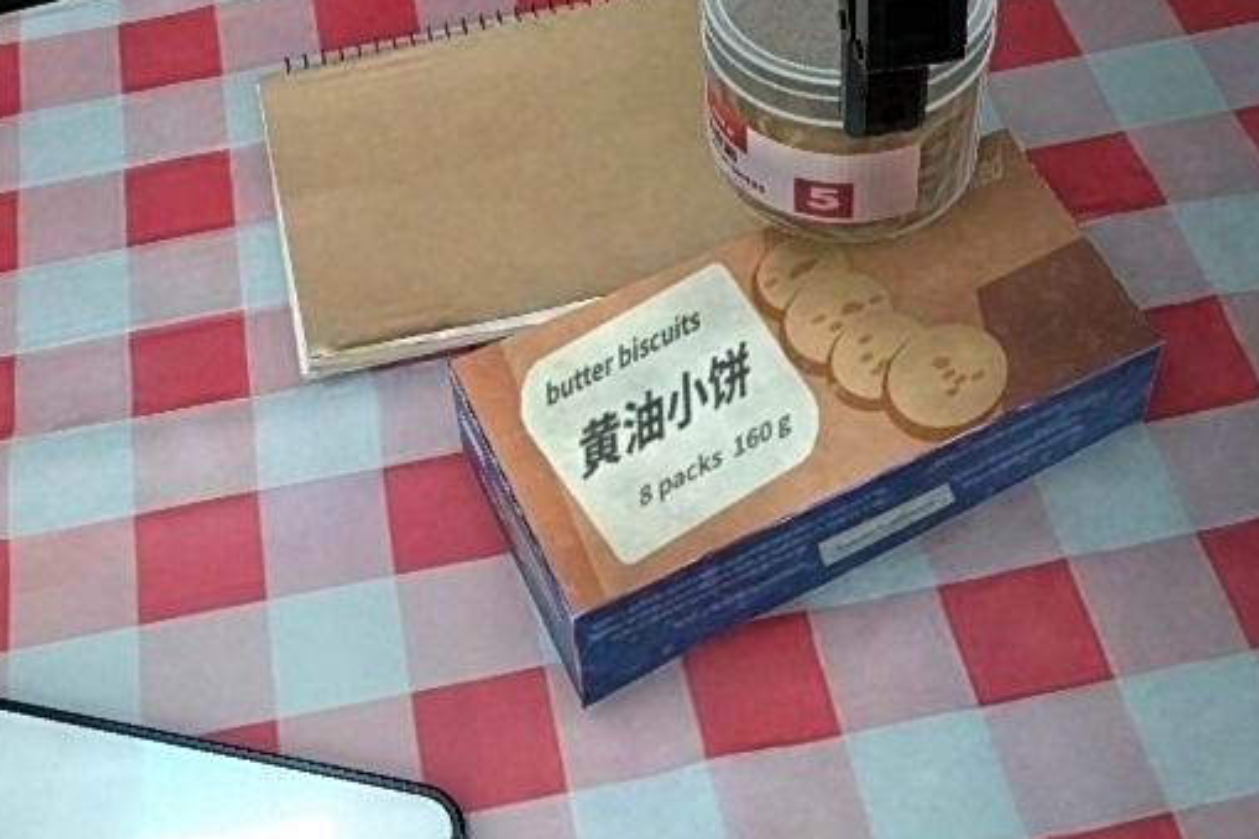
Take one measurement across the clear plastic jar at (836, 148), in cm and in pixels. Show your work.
Actual size ~ 7.7 cm
Edge pixels: (709, 145), (976, 152)
Size in the image = sqrt((976 - 709)**2 + (152 - 145)**2) = 267 px
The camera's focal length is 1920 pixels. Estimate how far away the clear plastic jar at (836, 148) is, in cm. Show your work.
Distance = focal length * actual size / size in the image = 1920 * 7.7 / 267 = 55.4 cm
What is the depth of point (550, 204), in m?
0.690
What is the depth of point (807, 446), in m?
0.565
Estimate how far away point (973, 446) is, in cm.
56.9
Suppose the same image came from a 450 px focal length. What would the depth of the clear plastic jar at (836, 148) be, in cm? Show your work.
Distance = focal length * actual size / size in the image = 450 * 7.7 / 267 = 13.0 cm
